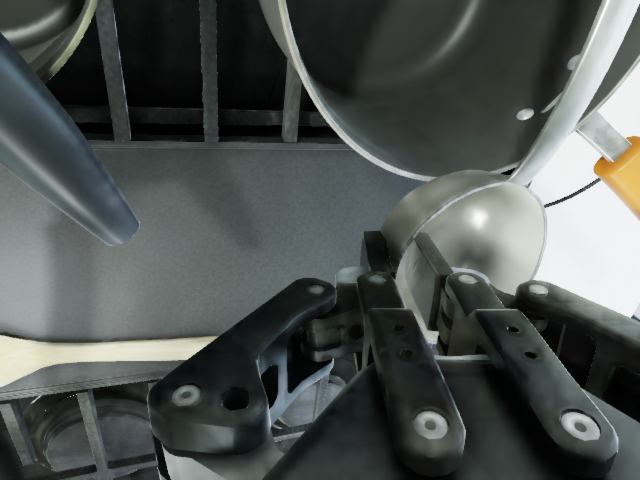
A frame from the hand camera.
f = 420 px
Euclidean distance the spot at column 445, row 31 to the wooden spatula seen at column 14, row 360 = 42cm.
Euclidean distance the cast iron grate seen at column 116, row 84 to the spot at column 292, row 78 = 11cm.
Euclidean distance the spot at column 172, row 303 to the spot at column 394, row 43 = 27cm.
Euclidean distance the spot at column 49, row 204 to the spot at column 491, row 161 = 29cm.
